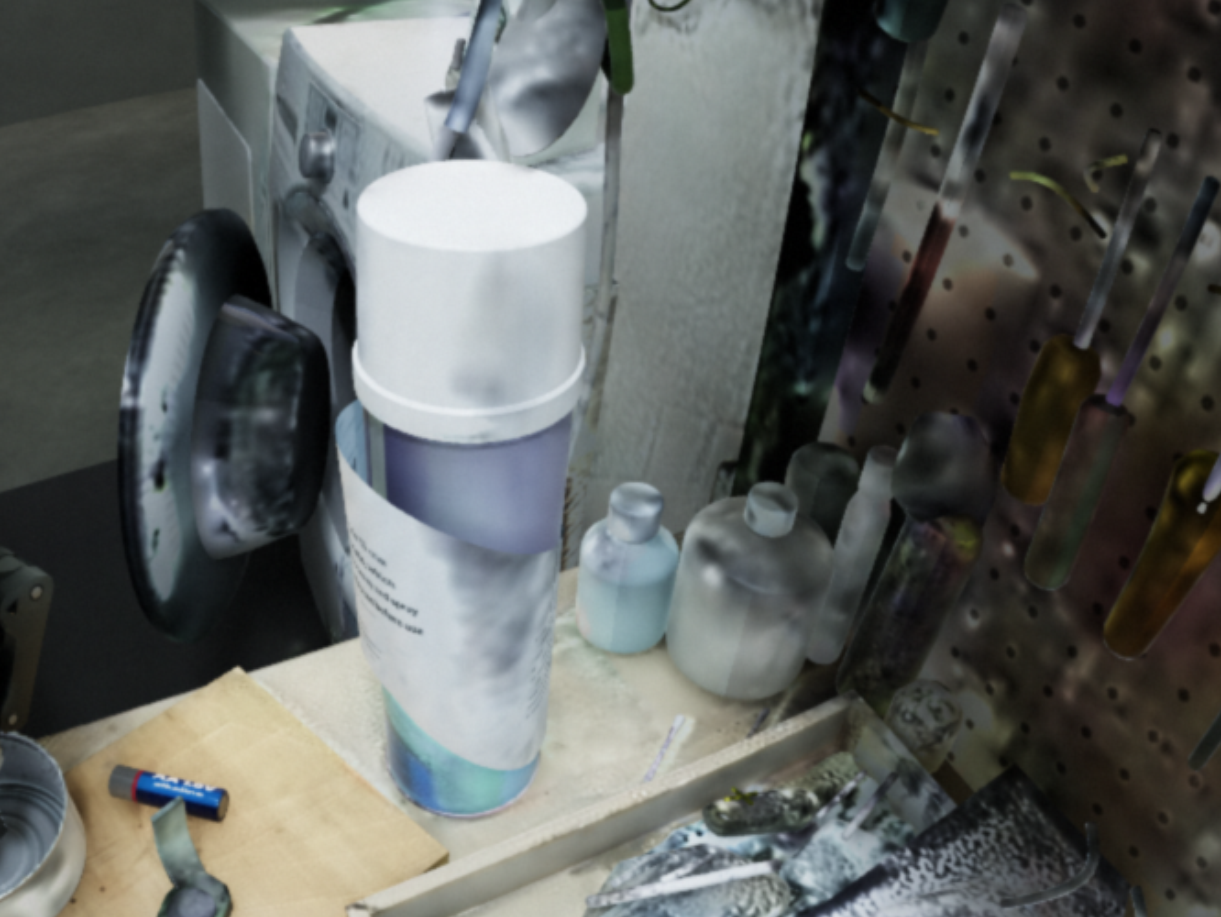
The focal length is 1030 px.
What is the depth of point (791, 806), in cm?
39.9
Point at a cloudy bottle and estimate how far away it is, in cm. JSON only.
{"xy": [785, 565], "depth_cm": 43.1}
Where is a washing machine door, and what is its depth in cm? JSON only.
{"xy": [209, 497], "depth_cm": 109.7}
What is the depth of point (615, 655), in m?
0.496
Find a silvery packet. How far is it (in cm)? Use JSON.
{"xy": [970, 905], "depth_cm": 34.8}
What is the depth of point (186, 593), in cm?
111.6
